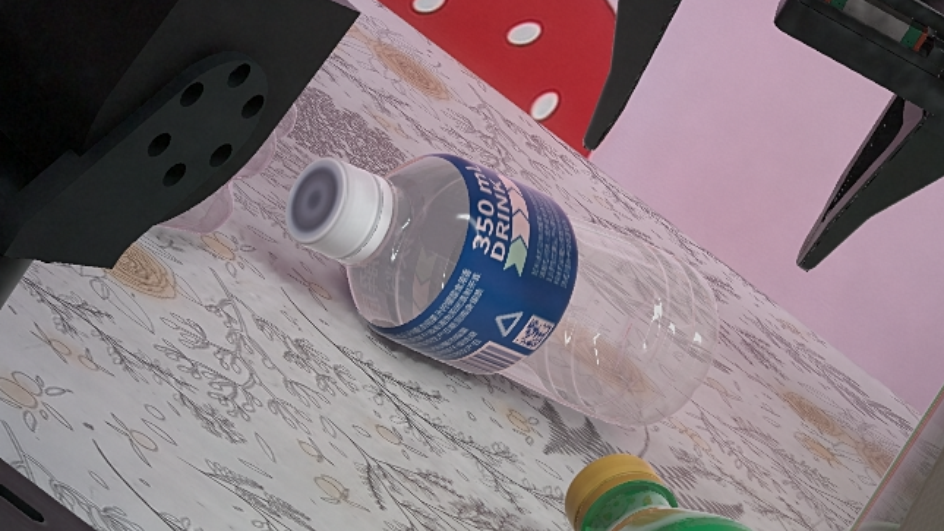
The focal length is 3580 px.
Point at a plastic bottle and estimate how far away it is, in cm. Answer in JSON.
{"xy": [571, 306], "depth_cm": 117.5}
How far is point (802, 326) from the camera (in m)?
1.519
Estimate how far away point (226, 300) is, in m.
1.106
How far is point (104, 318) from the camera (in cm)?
103.1
